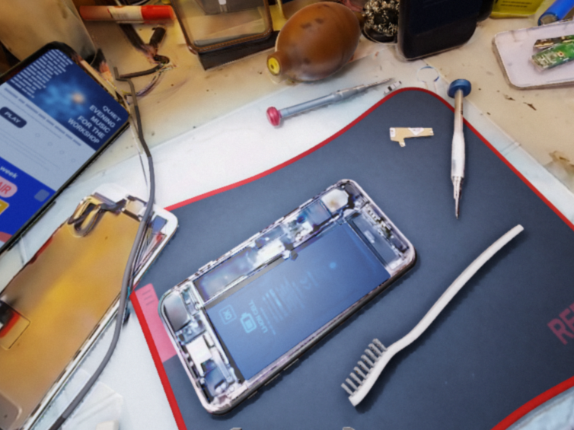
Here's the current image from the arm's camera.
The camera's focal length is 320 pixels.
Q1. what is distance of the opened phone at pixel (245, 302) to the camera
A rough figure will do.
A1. 0.20 m

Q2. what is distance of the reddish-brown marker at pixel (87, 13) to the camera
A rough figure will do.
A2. 0.32 m

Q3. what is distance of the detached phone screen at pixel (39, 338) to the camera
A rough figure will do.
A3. 0.21 m

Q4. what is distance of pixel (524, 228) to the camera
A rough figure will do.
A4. 0.22 m

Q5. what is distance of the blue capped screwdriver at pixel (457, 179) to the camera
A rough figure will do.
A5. 0.23 m

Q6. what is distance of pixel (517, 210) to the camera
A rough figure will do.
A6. 0.22 m

